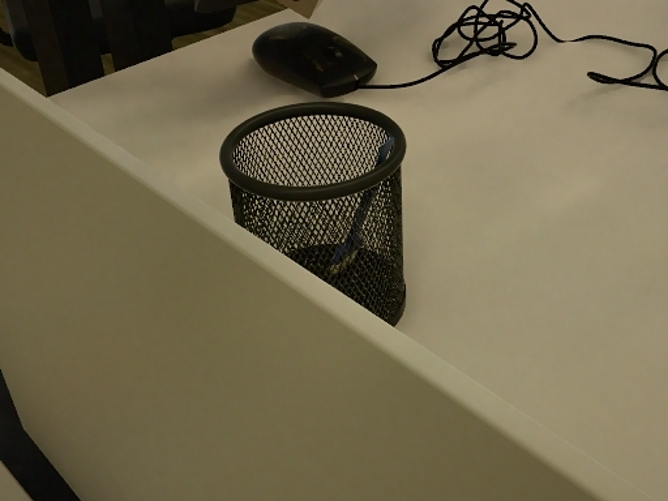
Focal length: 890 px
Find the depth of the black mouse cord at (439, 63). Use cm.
approx. 70.7 centimetres
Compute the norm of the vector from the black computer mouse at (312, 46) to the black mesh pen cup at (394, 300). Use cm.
approx. 28.7 centimetres
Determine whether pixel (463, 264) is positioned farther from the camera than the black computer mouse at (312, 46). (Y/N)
N
